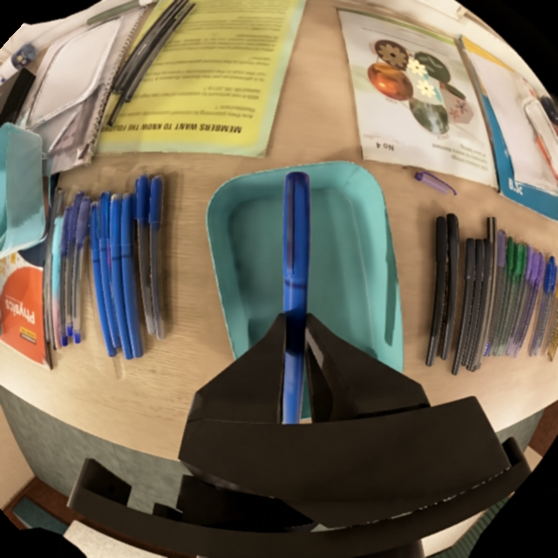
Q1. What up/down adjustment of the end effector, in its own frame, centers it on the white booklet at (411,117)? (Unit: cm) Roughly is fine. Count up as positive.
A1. 13

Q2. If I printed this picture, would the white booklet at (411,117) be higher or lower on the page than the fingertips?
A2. higher

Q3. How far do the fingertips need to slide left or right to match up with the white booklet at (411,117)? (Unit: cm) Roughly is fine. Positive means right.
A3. 13

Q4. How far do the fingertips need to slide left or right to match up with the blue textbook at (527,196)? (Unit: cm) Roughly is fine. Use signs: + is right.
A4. 32

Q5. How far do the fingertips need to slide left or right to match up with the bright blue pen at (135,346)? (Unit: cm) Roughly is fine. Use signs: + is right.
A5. -14

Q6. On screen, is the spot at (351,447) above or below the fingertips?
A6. below

